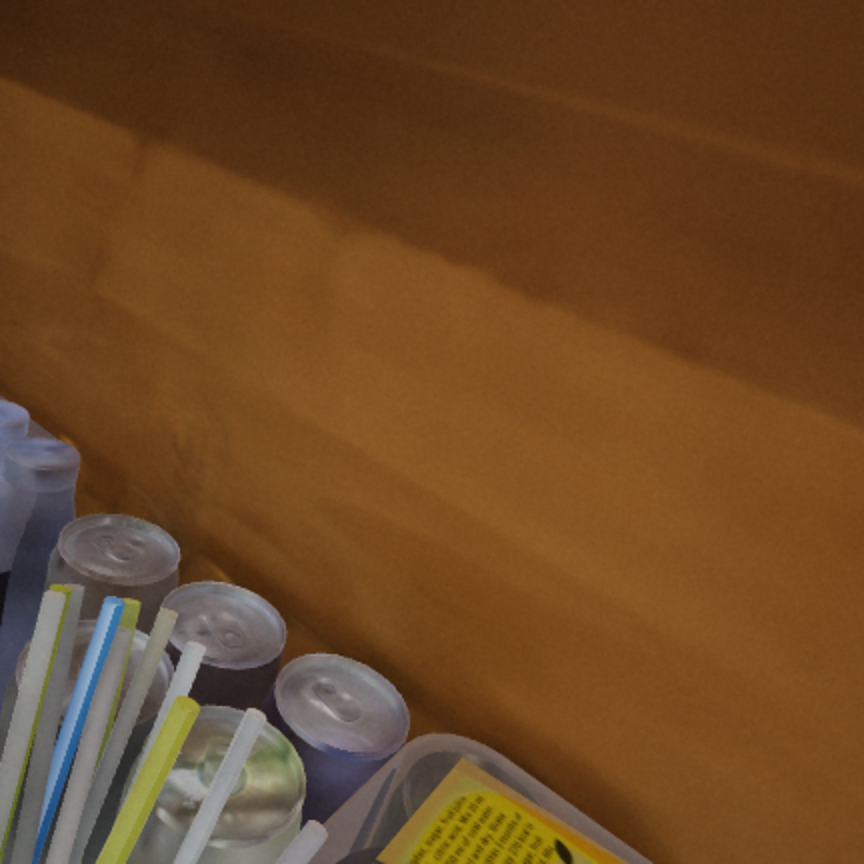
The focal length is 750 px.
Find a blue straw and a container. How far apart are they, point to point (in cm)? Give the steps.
Blue straw: pixel (85, 681), depth: about 20.1 cm
Container: pixel (379, 805), depth: about 23.3 cm
Difference across the image: about 9.4 cm
Depth difference = 23.3 - 20.1 = 3.2 cm
Total distance = sqrt(difference across the image^2 + depth difference^2) = sqrt(9.4^2 + 3.2^2) = 9.9 cm
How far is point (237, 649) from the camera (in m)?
0.296
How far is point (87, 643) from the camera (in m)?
0.271
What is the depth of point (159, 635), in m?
0.200
